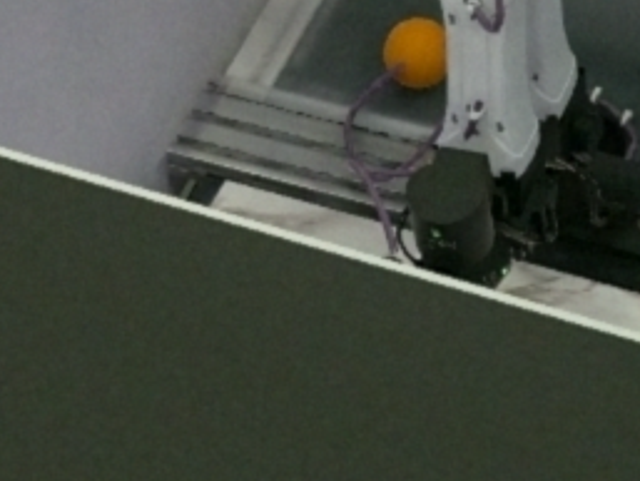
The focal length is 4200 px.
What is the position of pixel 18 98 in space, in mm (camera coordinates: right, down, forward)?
(-220, -104, 3079)

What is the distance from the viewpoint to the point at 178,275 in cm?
212.7

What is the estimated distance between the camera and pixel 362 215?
3321 millimetres

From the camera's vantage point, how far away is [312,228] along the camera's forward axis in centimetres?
330.2

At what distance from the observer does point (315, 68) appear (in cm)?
341.5

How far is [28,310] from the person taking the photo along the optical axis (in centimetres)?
221.1

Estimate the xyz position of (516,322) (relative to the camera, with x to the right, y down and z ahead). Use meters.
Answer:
(0.095, 0.040, 2.031)

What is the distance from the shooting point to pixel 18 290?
7.221 feet

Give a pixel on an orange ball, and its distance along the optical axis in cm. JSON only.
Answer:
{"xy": [427, 71], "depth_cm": 335.3}

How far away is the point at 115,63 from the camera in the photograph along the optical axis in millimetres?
3240

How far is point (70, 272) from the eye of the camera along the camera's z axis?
7.113 ft

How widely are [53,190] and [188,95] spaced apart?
1.29 m
